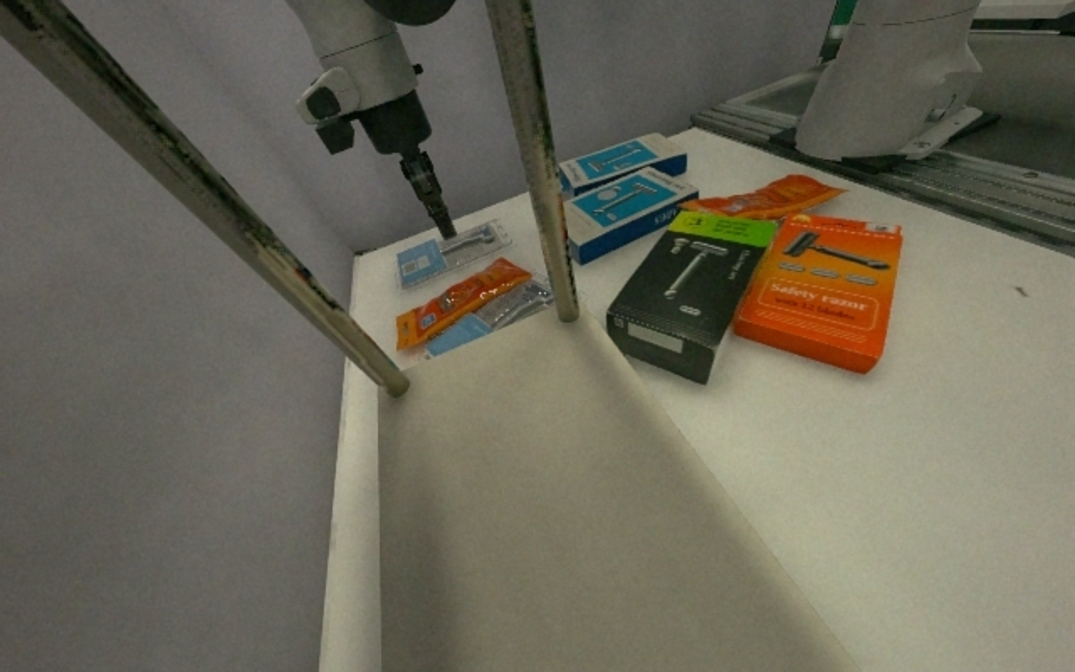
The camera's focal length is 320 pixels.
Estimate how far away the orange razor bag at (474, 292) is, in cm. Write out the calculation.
Actual span ≈ 17.8 cm
Opposite edges: (398, 336), (519, 267)
Span in pixels = √((519 - 398)² + (336 - 267)²) = 139 px
Distance from the camera = focal length · actual span / span in pixels = 320 · 17.8 / 139 = 41.0 cm
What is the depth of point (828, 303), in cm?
28.8
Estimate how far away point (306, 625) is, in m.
0.235
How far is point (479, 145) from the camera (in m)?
0.593
